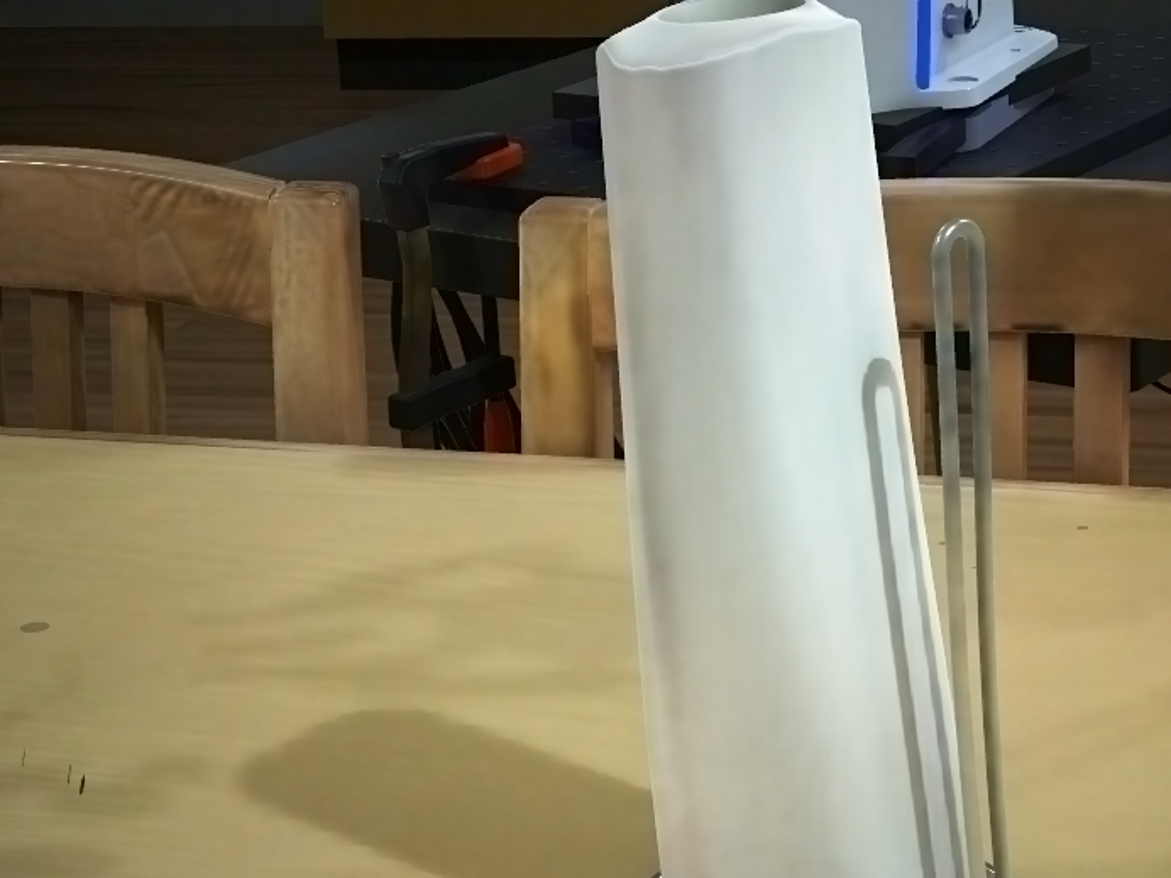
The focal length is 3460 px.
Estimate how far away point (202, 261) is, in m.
1.623
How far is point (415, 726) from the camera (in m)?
1.249
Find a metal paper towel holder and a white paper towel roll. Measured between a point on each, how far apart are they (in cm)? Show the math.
Metal paper towel holder: pixel (972, 828), depth ≈ 101.6 cm
White paper towel roll: pixel (814, 444), depth ≈ 99.1 cm
Difference in the image plane ≈ 12.2 cm
Depth difference = 101.6 − 99.1 = 2.5 cm
Straight-line distance = √(difference in the image plane² + depth difference²) = √(12.2² + 2.5²) = 12.5 cm
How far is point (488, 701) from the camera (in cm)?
126.8
